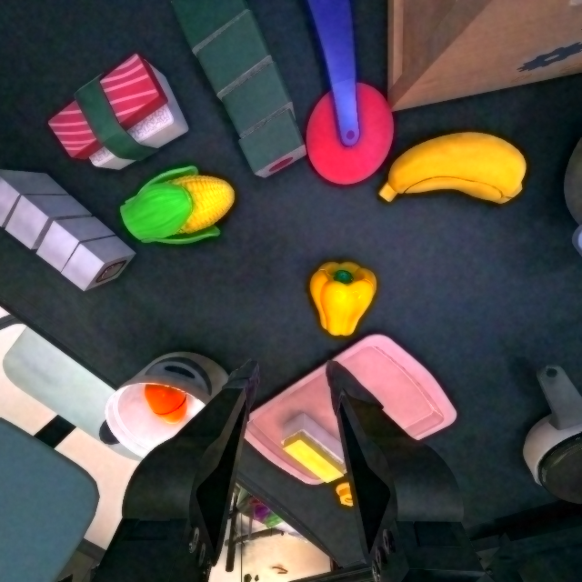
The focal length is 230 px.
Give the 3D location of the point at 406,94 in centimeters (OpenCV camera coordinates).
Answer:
(6.5, -11.2, 13.0)

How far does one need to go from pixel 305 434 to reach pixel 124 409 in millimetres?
191

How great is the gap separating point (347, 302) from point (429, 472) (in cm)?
10.8

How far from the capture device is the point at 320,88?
0.515ft

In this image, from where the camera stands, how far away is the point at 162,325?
0.795 ft

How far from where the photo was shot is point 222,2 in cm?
11.7

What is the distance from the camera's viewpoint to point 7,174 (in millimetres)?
165

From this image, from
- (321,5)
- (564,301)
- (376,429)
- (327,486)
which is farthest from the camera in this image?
(327,486)

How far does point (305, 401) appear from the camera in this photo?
26.6 cm

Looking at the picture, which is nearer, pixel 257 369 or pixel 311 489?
pixel 257 369

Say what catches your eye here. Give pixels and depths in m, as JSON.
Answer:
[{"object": "green sushi slice", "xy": [245, 45], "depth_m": 0.122}, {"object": "yellow orange bell pepper", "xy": [332, 305], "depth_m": 0.168}, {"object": "pan", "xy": [564, 411], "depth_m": 0.203}, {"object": "yellow block", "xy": [323, 466], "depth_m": 0.256}]

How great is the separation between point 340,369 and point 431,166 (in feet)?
0.446

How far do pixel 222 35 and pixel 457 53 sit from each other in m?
0.115

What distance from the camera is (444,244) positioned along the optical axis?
0.190 meters

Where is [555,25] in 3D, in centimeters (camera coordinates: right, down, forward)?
(10.0, -10.0, 8.7)

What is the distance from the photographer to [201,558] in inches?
2.81

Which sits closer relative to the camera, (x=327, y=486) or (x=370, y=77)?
(x=370, y=77)

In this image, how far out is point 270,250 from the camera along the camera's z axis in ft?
0.666
